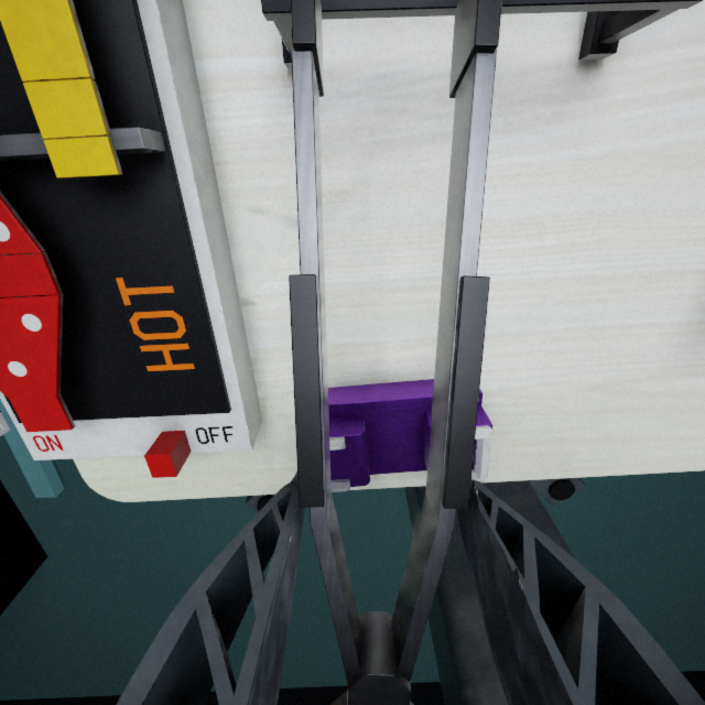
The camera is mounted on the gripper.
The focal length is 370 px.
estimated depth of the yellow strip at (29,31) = 4 in
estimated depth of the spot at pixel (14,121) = 5 in
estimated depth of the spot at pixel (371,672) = 3 in
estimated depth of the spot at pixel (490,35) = 3 in
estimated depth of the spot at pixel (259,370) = 8 in
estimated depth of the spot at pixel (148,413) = 7 in
